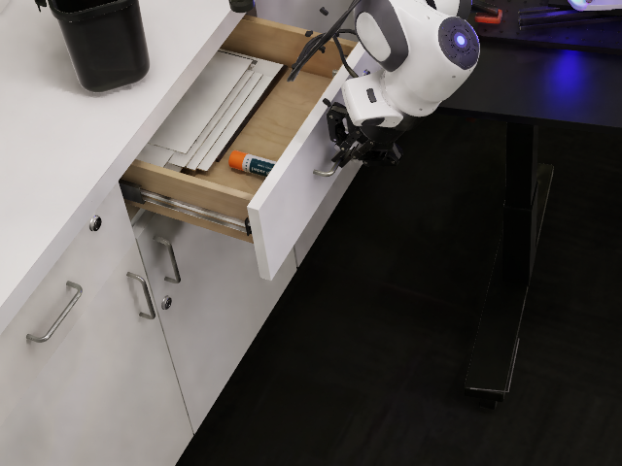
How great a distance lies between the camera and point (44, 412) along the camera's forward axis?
1.97m

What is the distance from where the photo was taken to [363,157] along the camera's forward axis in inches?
79.14

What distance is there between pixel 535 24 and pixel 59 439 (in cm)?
96.4

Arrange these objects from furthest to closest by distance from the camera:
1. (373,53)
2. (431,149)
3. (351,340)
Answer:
1. (431,149)
2. (351,340)
3. (373,53)

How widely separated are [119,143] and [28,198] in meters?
0.15

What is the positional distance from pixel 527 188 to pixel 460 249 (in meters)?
0.41

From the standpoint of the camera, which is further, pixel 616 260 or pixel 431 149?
pixel 431 149

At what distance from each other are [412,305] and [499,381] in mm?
310

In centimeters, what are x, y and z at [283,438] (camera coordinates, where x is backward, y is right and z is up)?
(-259.2, -5.3, -39.4)

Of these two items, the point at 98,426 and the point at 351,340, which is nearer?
the point at 98,426

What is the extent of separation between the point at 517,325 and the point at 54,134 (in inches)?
41.89

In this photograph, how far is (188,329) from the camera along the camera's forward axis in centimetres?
234.1

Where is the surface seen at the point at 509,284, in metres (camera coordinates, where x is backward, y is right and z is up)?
(-2.678, 0.394, -0.103)

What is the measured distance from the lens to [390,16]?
177.8 centimetres

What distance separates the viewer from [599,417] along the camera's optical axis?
2.55 metres

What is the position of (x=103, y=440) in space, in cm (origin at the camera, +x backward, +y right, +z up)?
(-216.9, -33.3, -33.3)

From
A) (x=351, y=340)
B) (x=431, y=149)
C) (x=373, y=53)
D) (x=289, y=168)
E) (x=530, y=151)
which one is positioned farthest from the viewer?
(x=431, y=149)

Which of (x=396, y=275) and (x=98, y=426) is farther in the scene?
(x=396, y=275)

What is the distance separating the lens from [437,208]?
294.2cm

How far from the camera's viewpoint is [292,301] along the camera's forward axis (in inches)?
110.65

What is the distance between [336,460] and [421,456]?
0.16m

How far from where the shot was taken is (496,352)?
2573 millimetres

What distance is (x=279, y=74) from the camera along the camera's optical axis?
2.21 metres
